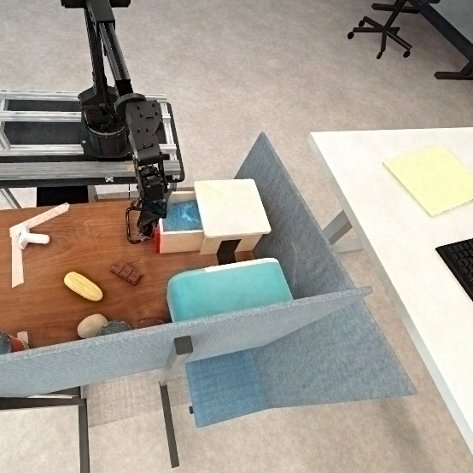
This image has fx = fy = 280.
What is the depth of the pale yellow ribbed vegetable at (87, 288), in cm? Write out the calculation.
True span ≈ 8.6 cm
Edge pixels: (65, 275), (102, 297)
Apparent span = √((102 − 65)² + (297 − 275)²) = 43 px
Distance from the camera = focal length × true span ÷ apparent span = 280 × 8.6 ÷ 43 = 56.0 cm
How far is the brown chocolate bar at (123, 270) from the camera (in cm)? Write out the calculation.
True span ≈ 6.6 cm
Edge pixels: (114, 265), (139, 280)
Apparent span = √((139 − 114)² + (280 − 265)²) = 29 px
Distance from the camera = focal length × true span ÷ apparent span = 280 × 6.6 ÷ 29 = 63.7 cm
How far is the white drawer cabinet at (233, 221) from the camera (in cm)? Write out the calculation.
True span ≈ 17.0 cm
Edge pixels: (229, 180), (236, 251)
Apparent span = √((236 − 229)² + (251 − 180)²) = 71 px
Distance from the camera = focal length × true span ÷ apparent span = 280 × 17.0 ÷ 71 = 67.0 cm
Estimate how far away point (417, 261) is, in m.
0.695
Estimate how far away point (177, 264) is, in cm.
65.0
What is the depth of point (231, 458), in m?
1.061
